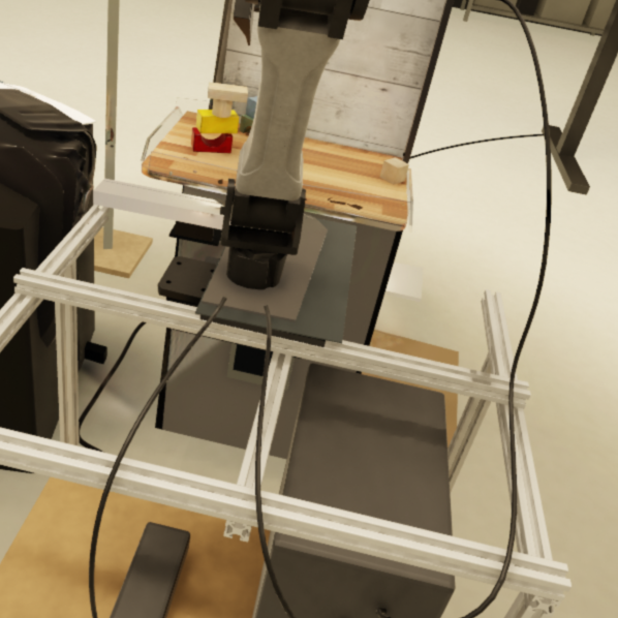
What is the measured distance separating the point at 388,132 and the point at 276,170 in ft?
1.82

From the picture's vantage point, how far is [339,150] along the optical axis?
1.14 m

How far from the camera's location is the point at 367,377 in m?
0.79

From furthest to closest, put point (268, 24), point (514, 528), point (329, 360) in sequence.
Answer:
point (329, 360), point (514, 528), point (268, 24)

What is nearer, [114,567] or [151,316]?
[151,316]

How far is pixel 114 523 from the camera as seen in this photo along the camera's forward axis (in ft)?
3.02

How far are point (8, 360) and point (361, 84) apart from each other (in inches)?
27.71

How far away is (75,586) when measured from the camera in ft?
2.76

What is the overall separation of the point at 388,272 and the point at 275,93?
0.51m

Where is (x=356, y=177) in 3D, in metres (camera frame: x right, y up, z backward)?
(0.074, 0.208, -1.067)

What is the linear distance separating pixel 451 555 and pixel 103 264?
4.332 ft

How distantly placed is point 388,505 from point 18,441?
1.094 feet

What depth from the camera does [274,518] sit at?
52.3 cm

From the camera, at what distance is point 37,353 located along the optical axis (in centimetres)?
104.6

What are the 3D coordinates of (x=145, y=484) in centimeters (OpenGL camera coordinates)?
(-12.5, -13.4, -52.2)

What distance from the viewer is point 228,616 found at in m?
0.85

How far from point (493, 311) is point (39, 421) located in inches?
29.53

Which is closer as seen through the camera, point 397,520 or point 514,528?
point 514,528

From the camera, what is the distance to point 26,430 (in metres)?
1.10

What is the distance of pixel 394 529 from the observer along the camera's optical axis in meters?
0.53

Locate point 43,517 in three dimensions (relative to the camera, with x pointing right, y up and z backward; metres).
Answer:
(-0.354, -0.278, -0.907)

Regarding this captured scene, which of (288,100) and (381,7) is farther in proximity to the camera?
(381,7)

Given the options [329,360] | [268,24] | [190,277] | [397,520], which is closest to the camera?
[268,24]
